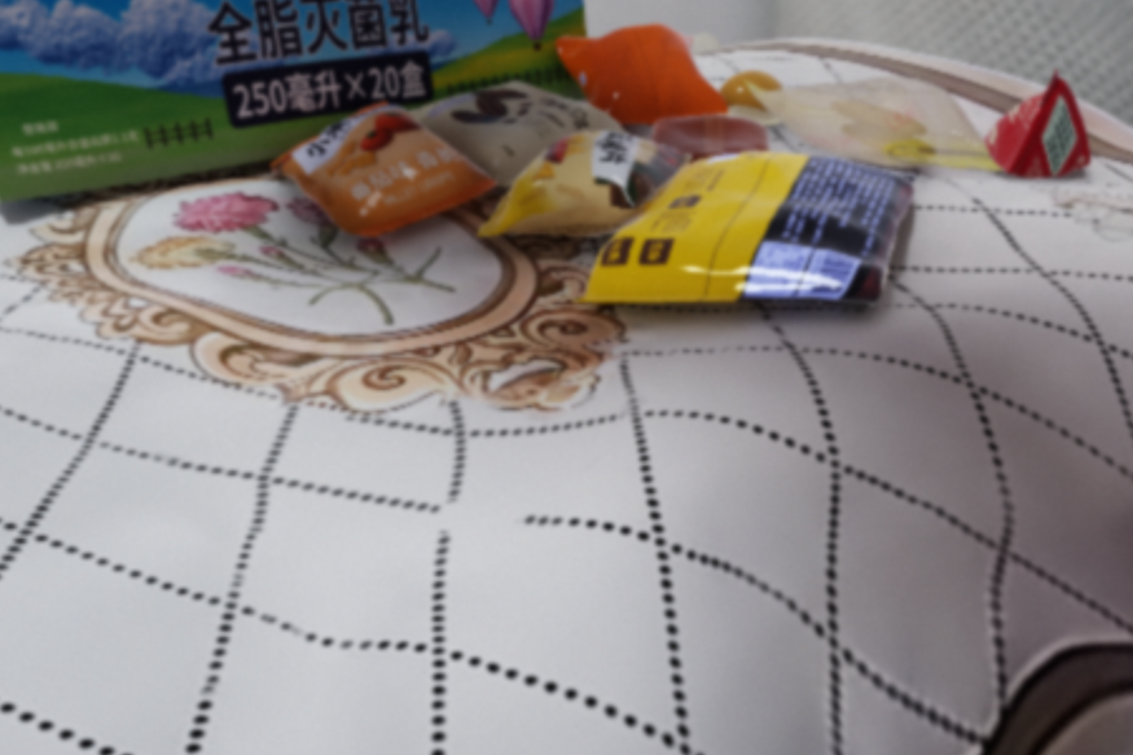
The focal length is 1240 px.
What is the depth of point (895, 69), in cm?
77.4
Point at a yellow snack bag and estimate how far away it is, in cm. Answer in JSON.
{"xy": [615, 184], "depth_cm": 52.5}
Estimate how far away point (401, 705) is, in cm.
28.8
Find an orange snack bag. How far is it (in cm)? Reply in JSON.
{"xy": [356, 187], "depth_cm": 57.3}
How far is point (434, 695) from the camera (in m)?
0.291
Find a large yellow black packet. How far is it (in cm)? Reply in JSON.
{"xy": [761, 245], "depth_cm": 47.8}
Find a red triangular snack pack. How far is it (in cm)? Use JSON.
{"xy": [1020, 134], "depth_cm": 62.5}
